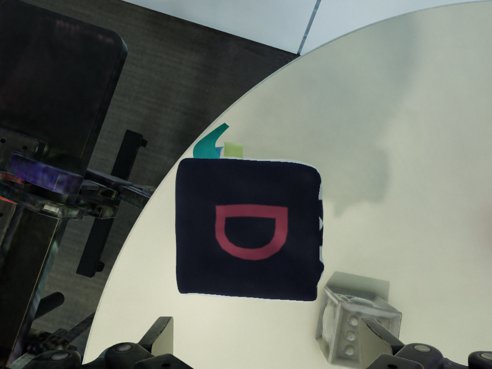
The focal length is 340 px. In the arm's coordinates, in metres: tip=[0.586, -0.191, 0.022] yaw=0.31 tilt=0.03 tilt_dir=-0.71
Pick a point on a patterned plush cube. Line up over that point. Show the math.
Patterned plush cube: at (217, 207)
Spot straight below the gripper: (255, 278)
Gap right in the picture ≈ -0.025 m
Gap up in the picture ≈ 0.060 m
Picture right, in the arm's axes = (cos(yaw), sin(yaw)) = (cos(0.31), sin(0.31)) = (0.952, 0.305)
Picture up, in the arm's axes = (-sin(yaw), cos(yaw)) = (-0.305, 0.952)
Move = gap right * picture right + gap up * picture up = -0.025 * (0.952, 0.305) + 0.060 * (-0.305, 0.952) = (-0.042, 0.049) m
New position = tip + move = (0.586, -0.191) + (-0.042, 0.049) = (0.544, -0.142) m
Distance to move = sqrt((-0.042)^2 + 0.049^2) = 0.065 m
Already lined up (within 0.02 m)? 0.065 >= 0.02, so no
